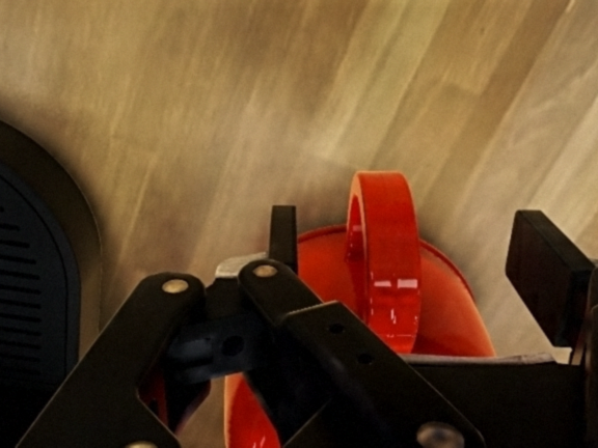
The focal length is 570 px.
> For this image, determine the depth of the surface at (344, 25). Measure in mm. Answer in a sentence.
Its depth is about 206 mm.
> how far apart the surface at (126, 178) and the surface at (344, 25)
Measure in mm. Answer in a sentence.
My estimate is 104 mm.
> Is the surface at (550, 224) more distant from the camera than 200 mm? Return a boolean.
false
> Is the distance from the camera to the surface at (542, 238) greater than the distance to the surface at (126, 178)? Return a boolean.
false
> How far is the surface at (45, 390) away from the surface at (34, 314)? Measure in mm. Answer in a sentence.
They're about 37 mm apart.
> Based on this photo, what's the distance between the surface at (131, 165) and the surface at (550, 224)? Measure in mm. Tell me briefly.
Looks like 155 mm.
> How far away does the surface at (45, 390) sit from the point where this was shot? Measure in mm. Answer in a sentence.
The camera is 236 mm from the surface at (45, 390).
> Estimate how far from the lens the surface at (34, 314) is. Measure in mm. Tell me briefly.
Maybe 220 mm.
